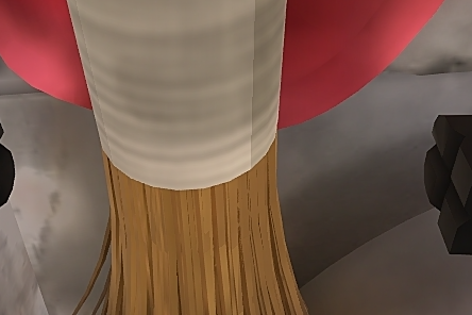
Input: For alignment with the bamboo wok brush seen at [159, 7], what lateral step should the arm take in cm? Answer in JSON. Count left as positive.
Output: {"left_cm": 1.1}
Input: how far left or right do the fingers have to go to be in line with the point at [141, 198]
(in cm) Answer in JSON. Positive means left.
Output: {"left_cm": 2.3}
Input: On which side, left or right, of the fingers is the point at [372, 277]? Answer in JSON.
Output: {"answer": "right"}
